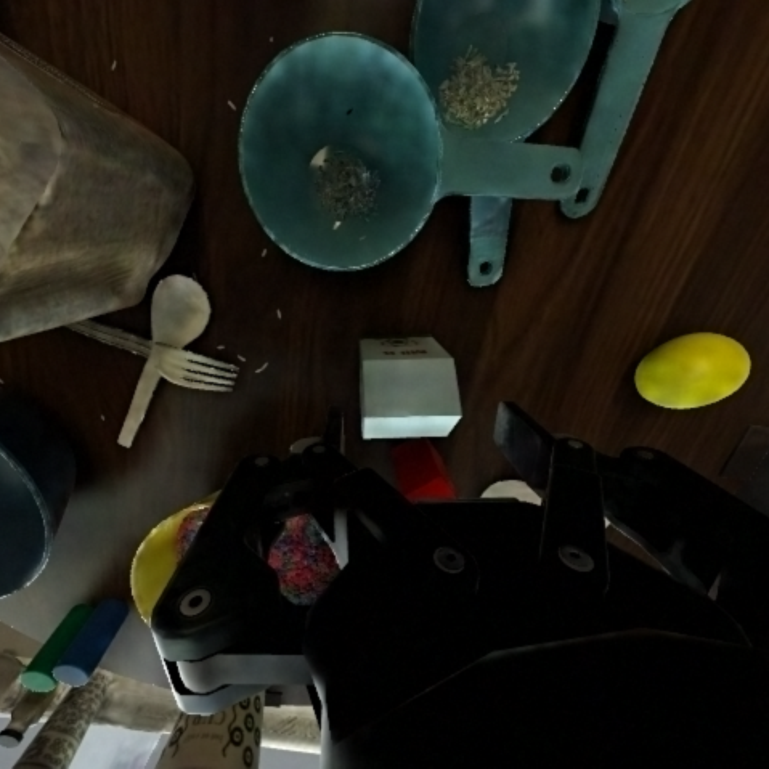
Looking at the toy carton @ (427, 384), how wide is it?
Approx. 52 millimetres
